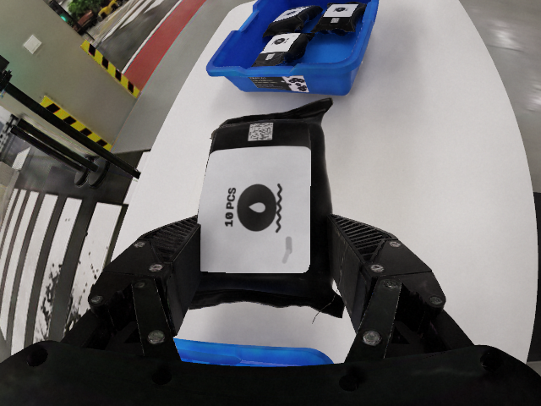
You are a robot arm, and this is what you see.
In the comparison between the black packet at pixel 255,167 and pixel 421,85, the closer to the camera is the black packet at pixel 255,167.
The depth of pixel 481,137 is 244 mm.
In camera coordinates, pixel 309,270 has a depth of 121 mm.
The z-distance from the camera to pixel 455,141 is 257 mm.
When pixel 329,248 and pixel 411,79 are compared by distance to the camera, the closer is pixel 329,248.
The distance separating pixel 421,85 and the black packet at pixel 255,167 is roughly 312 mm.
